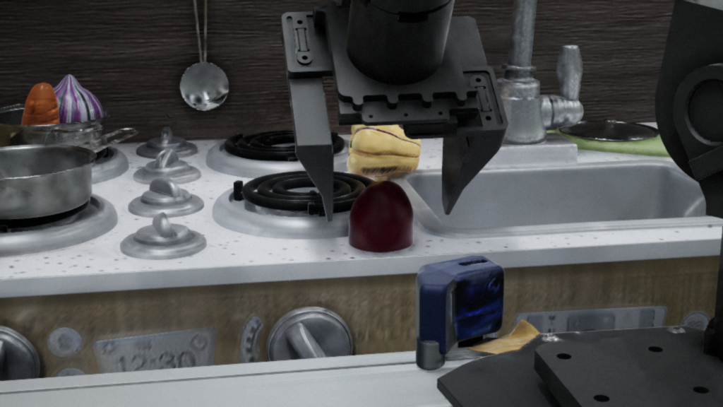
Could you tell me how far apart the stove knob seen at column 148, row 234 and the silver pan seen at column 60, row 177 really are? Approx. 67 mm.
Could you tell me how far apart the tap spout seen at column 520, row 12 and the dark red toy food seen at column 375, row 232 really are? Approx. 309 mm.
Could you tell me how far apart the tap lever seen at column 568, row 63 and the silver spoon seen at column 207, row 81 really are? Approx. 326 mm.
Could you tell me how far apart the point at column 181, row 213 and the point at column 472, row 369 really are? Approx. 335 mm.
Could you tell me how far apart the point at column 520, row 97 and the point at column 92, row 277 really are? Approx. 413 mm.
